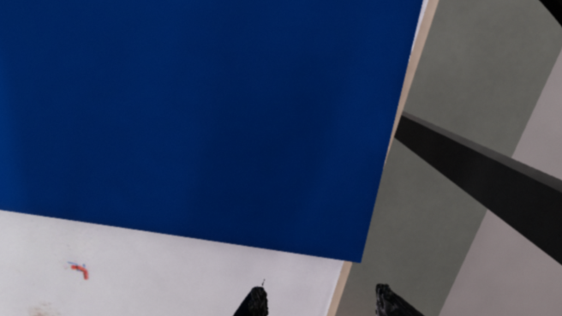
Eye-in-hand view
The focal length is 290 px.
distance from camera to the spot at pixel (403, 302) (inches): 3.3
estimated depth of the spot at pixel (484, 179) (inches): 10.7
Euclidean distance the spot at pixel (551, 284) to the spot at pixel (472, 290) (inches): 9.5
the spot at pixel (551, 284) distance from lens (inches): 36.3
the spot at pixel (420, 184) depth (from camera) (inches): 33.4
